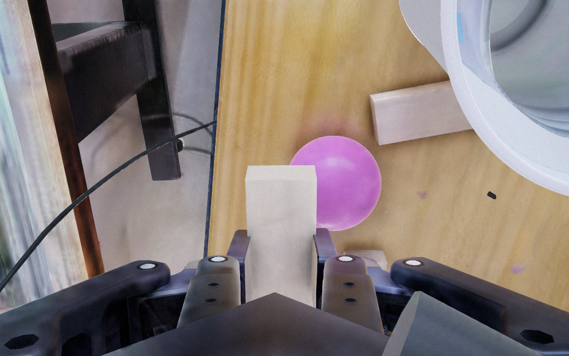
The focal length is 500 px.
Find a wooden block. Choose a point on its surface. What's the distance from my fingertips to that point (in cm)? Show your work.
Where the fingertips would meet: at (282, 256), depth ≈ 18.8 cm
Wooden block: at (413, 104), depth ≈ 25.7 cm
Ahead = object depth − fingertip depth = 25.7 − 18.8 = 6.9 cm
Right of the fingertips ≈ 6.7 cm
Down from the fingertips ≈ -6.7 cm
Total distance = √(ahead² + right² + down²) = √(6.9² + 6.7² + (-6.7)²) = 11.7 cm
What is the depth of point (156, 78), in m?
1.104
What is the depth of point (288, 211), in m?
0.172
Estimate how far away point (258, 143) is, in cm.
28.1
